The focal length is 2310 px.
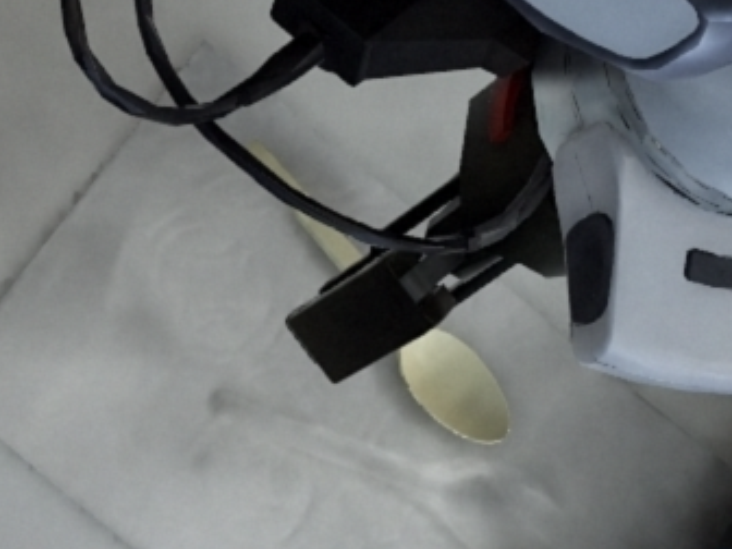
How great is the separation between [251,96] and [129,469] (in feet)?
0.698

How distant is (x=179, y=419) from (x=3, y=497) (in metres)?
0.073

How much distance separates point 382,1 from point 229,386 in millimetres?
220

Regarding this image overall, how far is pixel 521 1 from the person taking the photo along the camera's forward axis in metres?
0.596

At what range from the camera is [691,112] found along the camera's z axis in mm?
631

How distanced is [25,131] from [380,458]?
0.585 feet

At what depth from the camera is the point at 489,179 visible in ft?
2.358

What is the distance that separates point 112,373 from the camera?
82.3cm

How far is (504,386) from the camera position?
0.892 meters

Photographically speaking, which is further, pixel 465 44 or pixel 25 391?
pixel 25 391

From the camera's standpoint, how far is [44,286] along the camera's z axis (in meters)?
0.820

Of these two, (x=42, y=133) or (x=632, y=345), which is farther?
(x=42, y=133)

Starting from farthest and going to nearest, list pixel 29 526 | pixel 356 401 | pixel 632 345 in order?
pixel 356 401 > pixel 29 526 > pixel 632 345

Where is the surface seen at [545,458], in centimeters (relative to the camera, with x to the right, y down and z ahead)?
(6.9, 7.1, 89.1)

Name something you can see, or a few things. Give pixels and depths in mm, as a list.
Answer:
- cream plastic spoon [462, 395]: 878 mm

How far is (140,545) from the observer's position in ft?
2.655

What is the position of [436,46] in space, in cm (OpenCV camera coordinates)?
(2.1, -6.6, 67.5)

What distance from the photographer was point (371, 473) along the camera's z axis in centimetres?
85.7
